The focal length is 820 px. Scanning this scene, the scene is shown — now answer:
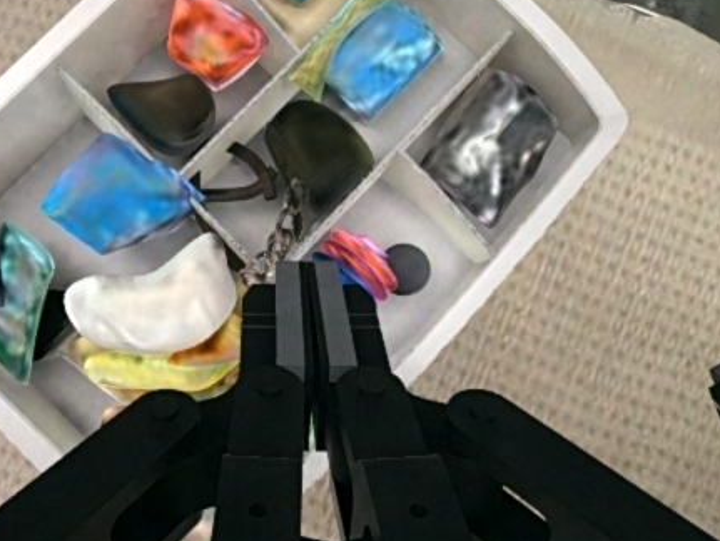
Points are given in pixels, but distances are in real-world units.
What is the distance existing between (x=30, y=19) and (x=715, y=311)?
444mm

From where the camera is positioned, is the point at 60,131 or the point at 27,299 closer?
the point at 27,299

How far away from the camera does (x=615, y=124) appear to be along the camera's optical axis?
0.284 m

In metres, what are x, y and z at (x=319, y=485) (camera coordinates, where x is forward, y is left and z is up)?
(0.467, 0.023, -0.121)

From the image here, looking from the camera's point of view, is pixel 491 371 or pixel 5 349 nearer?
pixel 5 349

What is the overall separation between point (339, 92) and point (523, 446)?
0.172 m

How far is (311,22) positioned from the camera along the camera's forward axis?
270 millimetres

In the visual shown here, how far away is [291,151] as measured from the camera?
24.9 cm

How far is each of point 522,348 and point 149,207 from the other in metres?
0.301

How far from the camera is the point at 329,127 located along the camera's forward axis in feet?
0.838

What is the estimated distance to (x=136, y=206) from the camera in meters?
0.241

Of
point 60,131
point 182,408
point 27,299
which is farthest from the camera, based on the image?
point 60,131

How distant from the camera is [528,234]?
0.279m

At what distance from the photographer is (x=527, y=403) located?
48.8 cm

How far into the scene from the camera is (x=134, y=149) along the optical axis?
0.244 metres

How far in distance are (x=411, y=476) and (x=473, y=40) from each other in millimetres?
212

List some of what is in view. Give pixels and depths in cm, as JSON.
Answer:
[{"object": "black silver packet", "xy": [522, 124], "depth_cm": 29.6}, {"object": "red packet", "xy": [209, 44], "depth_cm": 25.6}, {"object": "blue packet", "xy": [132, 189], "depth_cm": 24.0}]

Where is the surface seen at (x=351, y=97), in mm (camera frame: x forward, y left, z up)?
(280, 3, 59)
